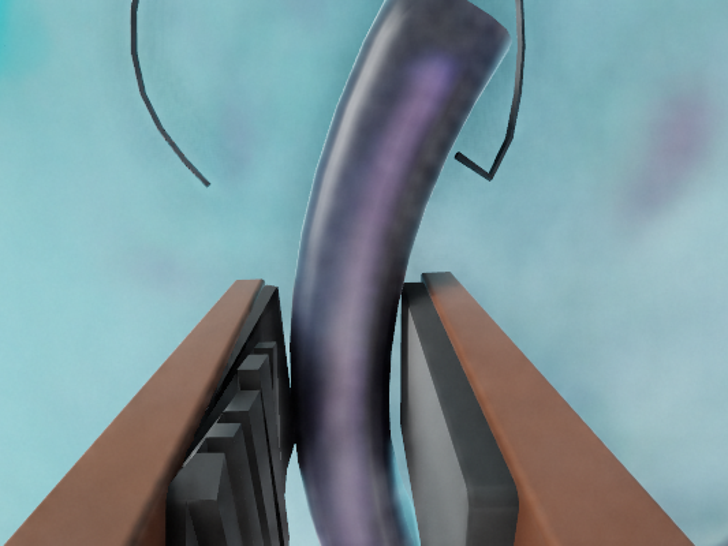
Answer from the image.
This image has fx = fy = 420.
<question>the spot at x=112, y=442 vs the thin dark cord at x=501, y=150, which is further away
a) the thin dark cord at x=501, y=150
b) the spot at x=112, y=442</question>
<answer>a</answer>
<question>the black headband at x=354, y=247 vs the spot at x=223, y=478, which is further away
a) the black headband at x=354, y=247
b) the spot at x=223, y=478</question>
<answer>a</answer>
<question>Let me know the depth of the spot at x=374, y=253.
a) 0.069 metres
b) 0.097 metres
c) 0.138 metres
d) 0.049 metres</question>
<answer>d</answer>
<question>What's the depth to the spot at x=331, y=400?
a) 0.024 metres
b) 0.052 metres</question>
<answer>b</answer>
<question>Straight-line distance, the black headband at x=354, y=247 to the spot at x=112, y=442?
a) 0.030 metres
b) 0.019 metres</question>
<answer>a</answer>
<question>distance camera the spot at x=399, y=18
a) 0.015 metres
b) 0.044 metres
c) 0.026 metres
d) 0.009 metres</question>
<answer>b</answer>
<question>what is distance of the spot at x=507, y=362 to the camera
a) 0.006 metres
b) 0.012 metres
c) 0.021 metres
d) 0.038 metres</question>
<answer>d</answer>
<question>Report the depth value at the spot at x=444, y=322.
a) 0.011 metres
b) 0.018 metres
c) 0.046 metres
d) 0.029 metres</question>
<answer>c</answer>
